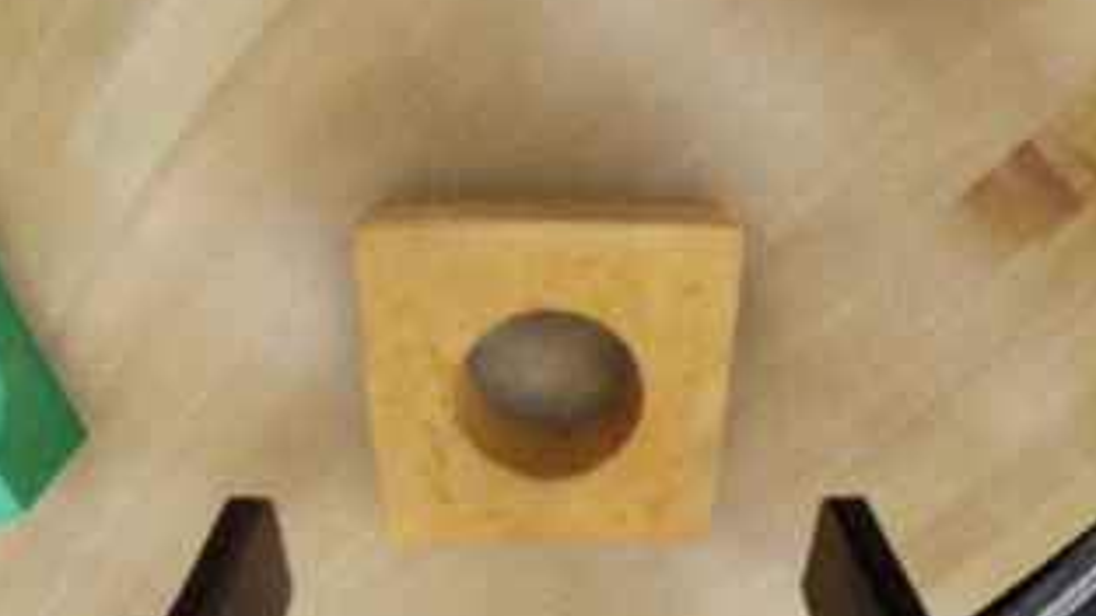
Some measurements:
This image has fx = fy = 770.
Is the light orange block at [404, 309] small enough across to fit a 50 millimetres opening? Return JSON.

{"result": false}

